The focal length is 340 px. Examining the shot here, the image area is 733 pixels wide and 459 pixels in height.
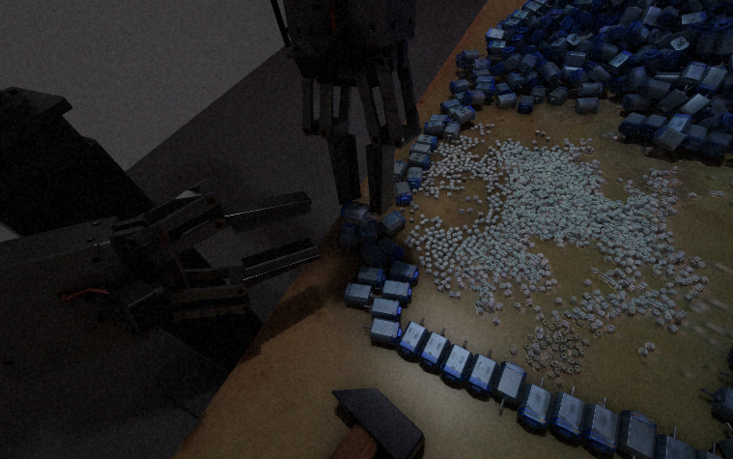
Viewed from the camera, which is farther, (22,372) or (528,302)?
(528,302)

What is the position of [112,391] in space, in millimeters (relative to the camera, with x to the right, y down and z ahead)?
(-826, 527, 1090)

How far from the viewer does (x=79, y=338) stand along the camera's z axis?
21.9 centimetres

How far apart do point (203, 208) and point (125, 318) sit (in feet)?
0.272

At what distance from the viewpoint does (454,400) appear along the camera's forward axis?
0.262 metres

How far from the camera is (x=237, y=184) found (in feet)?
5.498

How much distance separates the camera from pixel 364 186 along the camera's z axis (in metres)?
0.433

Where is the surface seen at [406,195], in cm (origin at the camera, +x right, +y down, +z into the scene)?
(4.6, -3.9, 39.1)

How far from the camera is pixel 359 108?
1941 millimetres

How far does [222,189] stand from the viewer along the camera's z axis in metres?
1.665

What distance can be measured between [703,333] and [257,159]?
1790 mm

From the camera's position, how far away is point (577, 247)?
32.9 centimetres

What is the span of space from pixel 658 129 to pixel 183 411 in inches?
50.14

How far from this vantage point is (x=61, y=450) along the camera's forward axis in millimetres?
998

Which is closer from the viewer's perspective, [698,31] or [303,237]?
[698,31]

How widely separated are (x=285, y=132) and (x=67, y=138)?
1.485 metres

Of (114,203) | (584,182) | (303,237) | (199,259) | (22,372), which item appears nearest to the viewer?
(22,372)
